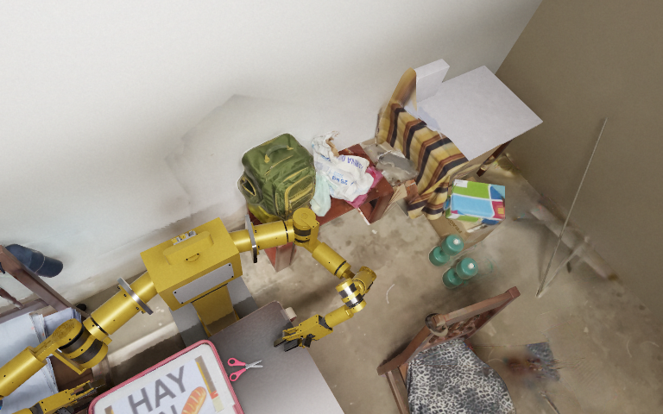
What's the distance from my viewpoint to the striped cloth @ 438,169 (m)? 2.29 m
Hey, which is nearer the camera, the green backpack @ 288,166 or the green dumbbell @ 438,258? the green backpack
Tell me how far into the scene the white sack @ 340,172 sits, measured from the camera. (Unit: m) 2.21 m
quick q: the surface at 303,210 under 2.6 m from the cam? yep
